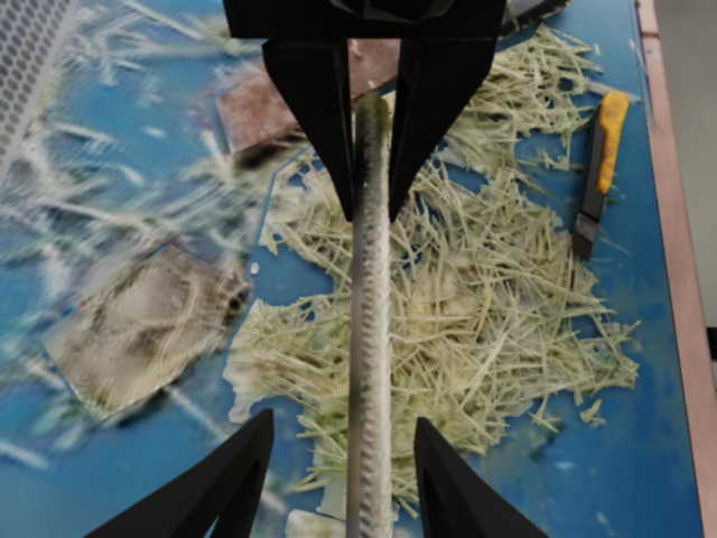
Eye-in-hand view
Figure out whether pixel (x=510, y=277) lies left or right of the hand. Right for pixel (x=510, y=277).
L/R offset to the yellow utility knife near (x=587, y=213) from the tips? Roughly 18.8 centimeters to the right for the yellow utility knife near (x=587, y=213).
How far is it from the fingertips to pixel (x=523, y=81)? My estimate: 33.0 centimeters.
What is the Euclidean distance from the gripper fingertips to pixel (x=580, y=386)? Looks like 20.9 centimeters.
